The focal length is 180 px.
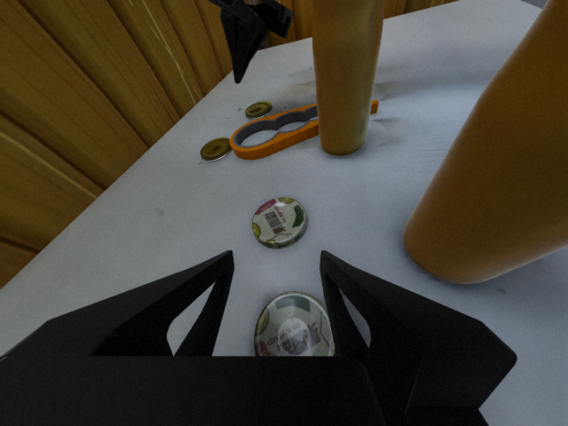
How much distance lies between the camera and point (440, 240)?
0.099 metres

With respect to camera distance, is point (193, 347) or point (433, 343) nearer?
point (433, 343)

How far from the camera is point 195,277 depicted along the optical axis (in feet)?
0.223

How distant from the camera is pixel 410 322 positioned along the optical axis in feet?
0.130

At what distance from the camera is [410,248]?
0.419ft

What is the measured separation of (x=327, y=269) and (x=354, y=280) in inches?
1.30

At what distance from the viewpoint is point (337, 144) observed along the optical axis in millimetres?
206

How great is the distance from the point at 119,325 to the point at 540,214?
12.8 centimetres

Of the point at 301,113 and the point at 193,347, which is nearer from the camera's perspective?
the point at 193,347

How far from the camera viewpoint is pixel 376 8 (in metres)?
0.127

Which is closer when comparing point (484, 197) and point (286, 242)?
point (484, 197)

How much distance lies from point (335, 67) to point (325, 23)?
0.092 feet

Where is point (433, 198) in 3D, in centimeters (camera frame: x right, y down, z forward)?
(8.0, -0.8, 9.5)

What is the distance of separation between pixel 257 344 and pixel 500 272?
0.147 metres

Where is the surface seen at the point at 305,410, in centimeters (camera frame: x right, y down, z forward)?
(0.3, 3.0, 2.7)

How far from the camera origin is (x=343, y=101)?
6.66 inches

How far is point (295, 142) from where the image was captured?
0.847 feet

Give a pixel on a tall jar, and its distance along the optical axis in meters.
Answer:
(340, 91), 0.163 meters
